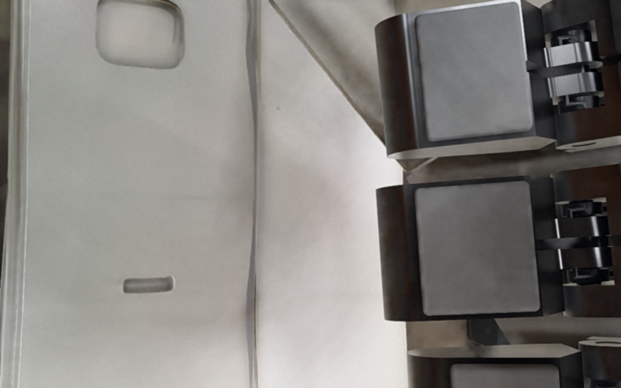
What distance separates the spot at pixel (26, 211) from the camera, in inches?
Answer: About 11.5 inches
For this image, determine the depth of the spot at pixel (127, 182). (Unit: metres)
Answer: About 0.309 metres
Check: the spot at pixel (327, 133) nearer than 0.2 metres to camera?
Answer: No
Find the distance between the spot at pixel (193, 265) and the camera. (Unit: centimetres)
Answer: About 32.0 centimetres
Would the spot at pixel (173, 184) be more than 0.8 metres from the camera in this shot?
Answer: No
